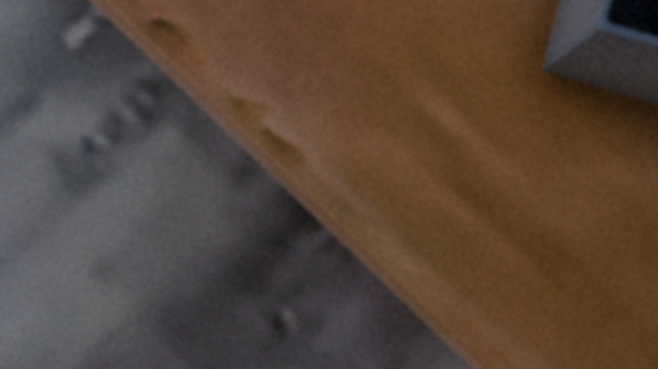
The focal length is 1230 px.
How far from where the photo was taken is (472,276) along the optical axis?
1.068ft

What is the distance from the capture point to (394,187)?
0.33 metres

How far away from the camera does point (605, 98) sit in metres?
0.34

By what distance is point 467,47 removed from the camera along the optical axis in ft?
1.10

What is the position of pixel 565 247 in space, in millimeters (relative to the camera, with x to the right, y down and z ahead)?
(63, 17, 328)

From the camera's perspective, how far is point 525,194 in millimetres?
330

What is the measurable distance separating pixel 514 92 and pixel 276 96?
0.213ft

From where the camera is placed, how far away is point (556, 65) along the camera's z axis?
1.055ft

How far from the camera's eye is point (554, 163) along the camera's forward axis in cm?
33.1

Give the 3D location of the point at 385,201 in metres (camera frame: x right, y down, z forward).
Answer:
(0.015, 0.004, 0.327)

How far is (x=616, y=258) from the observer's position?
0.33m

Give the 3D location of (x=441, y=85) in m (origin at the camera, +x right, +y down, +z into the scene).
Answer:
(0.031, -0.027, 0.333)

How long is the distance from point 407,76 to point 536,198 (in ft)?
0.16

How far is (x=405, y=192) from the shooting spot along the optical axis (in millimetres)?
328

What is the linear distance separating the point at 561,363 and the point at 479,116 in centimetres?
6.9
